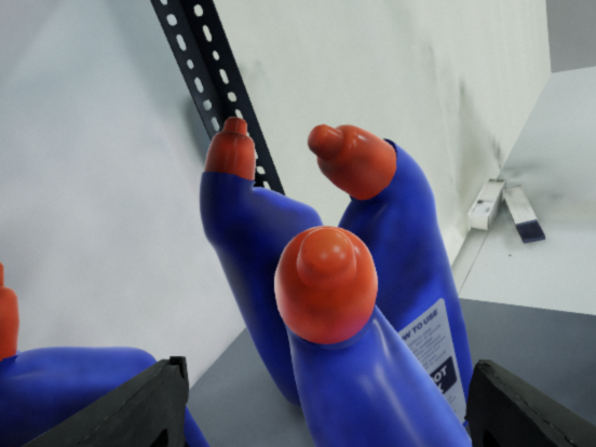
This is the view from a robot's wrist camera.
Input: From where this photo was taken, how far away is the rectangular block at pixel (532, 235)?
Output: approx. 1.827 metres
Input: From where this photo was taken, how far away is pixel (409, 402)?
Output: approx. 0.132 metres
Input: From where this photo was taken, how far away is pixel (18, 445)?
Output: approx. 0.186 metres
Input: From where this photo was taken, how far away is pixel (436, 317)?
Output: approx. 0.241 metres
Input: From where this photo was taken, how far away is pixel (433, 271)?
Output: approx. 0.232 metres
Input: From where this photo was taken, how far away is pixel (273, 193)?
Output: approx. 0.304 metres
